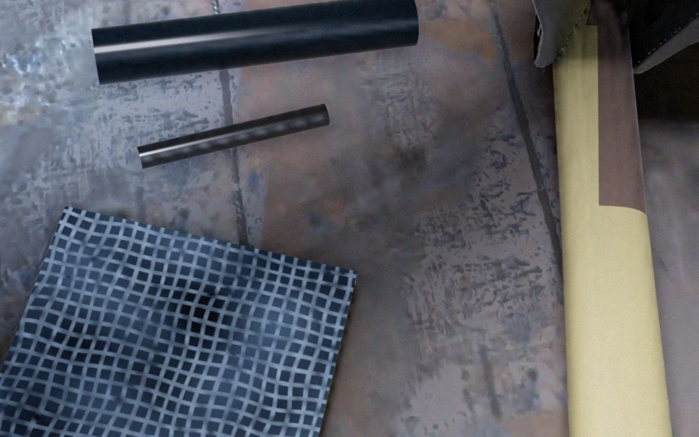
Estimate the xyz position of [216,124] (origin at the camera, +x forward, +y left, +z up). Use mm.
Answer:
(450, 49, 35)

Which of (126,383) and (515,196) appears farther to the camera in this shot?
(515,196)

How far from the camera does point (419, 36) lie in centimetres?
47.8

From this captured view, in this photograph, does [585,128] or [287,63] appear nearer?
[585,128]

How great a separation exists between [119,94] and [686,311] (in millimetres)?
219

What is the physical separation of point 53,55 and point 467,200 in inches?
6.49

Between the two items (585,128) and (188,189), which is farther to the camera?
(188,189)

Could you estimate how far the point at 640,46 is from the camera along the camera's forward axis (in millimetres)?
399

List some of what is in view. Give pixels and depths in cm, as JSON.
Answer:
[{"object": "thick black cylinder", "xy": [113, 56], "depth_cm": 43.9}, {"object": "short dark rod", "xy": [204, 142], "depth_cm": 43.6}]

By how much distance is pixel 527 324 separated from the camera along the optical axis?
418 millimetres

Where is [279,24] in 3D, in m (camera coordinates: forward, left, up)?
(0.449, 0.026, 0.071)

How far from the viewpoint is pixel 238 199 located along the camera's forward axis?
0.435 m

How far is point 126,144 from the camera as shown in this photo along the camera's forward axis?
1.452 feet

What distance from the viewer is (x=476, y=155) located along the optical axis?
452mm

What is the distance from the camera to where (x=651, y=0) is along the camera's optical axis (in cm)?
39.8

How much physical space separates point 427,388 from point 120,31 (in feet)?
0.555

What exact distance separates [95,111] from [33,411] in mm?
124

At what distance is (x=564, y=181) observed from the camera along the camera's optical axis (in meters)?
0.378
